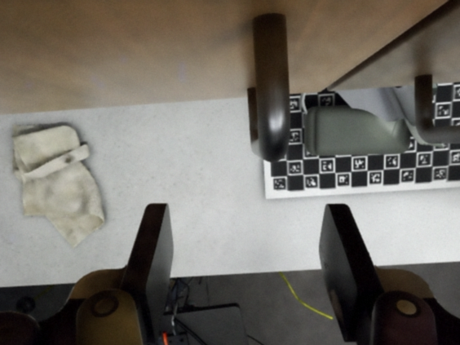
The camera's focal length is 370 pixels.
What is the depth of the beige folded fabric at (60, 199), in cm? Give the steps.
True size: about 24.3 cm
Opposite edges: (43, 127), (72, 247)
Size in the image = sqrt((72 - 43)^2 + (247 - 127)^2) = 123 px
Depth = focal length * true size / size in the image = 370 * 24.3 / 123 = 73.1 cm
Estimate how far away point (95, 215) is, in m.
0.74
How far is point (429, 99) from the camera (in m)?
0.18
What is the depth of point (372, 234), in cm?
73.2
